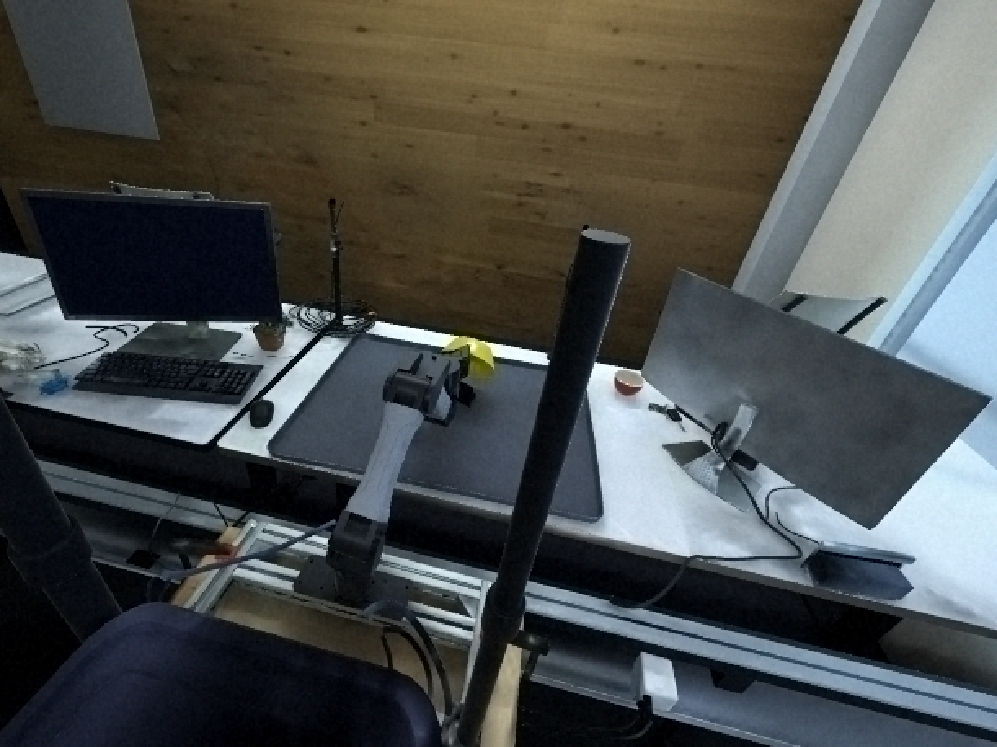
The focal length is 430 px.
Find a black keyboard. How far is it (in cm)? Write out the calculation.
Position in the image: (196, 375)
Endpoints: (83, 369), (251, 385)
Apparent span = sqrt((251 - 83)^2 + (385 - 369)^2) = 169 px
Actual span ≈ 45.0 cm
Depth = focal length * actual span / apparent span = 430 * 45.0 / 169 = 114.5 cm
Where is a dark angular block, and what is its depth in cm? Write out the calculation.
Position in the image: (873, 579)
Endpoints: (854, 593), (861, 546)
Apparent span = sqrt((861 - 854)^2 + (593 - 546)^2) = 48 px
Actual span ≈ 9.6 cm
Depth = focal length * actual span / apparent span = 430 * 9.6 / 48 = 86.0 cm
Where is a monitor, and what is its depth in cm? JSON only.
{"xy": [846, 406], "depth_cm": 88.6}
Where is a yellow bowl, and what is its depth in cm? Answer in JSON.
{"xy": [478, 353], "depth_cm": 122.5}
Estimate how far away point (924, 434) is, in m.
0.80
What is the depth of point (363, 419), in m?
1.19
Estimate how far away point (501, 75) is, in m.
2.41
